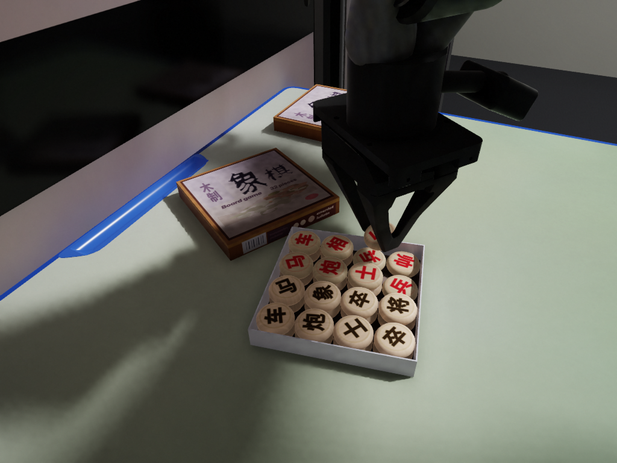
Question: Compared with the printed box lid near x=275, y=194, is the spot at x=375, y=283 farther from the camera?
Answer: No.

Question: What is the true 3D distance from the spot at x=138, y=94 to the printed box lid near x=275, y=194? Give it in metres. Reply in plain English.
Answer: The printed box lid near x=275, y=194 lies at a distance from the spot at x=138, y=94 of about 0.162 meters.

Question: How far from the camera would you say the spot at x=282, y=339 is? Give it in metres. Reply in plain English.
Answer: From the lens, the spot at x=282, y=339 is about 0.293 meters away.

Question: Calculate the distance from the spot at x=375, y=283 to the spot at x=265, y=204. Give it in metres. Reply in plain English.
Answer: A string stretched from the spot at x=375, y=283 to the spot at x=265, y=204 would measure 0.132 meters.

Question: What's the distance from my viewpoint to the spot at x=397, y=31? Give it in metres. Reply in plain English.
Answer: Looking through the camera, the spot at x=397, y=31 is about 0.217 meters away.

